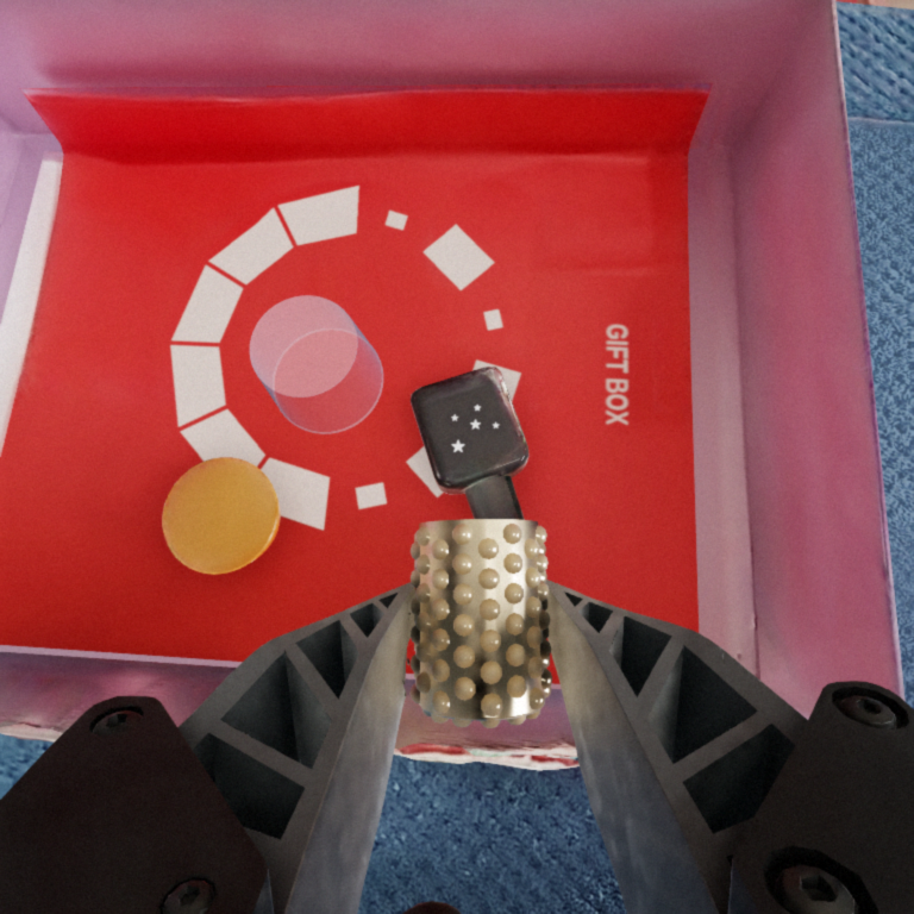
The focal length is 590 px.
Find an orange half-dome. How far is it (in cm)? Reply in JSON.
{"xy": [205, 512], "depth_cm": 20.0}
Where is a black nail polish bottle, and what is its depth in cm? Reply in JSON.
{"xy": [458, 406], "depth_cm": 20.3}
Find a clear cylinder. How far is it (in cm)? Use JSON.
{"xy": [326, 357], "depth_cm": 19.3}
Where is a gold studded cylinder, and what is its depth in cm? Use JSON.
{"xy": [465, 674], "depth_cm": 9.6}
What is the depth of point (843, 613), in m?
0.157
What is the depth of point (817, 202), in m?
0.182
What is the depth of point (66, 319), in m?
0.238
